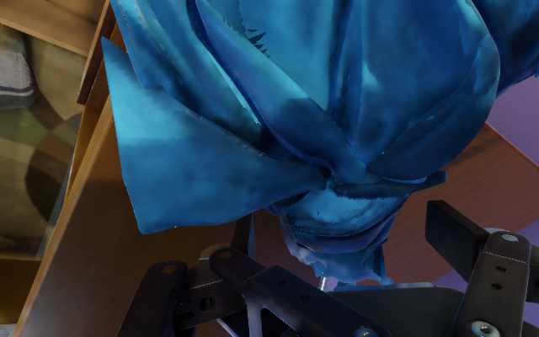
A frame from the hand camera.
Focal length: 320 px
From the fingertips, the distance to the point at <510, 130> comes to 34.2 centimeters.
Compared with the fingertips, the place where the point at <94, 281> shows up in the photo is lower.
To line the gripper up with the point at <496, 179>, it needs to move 13.7 centimeters to the right.
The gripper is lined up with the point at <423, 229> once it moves 9.7 centimeters to the right and 5.6 centimeters down.
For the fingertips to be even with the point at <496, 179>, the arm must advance 7.2 centimeters.
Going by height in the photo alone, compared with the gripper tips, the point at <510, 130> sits higher.
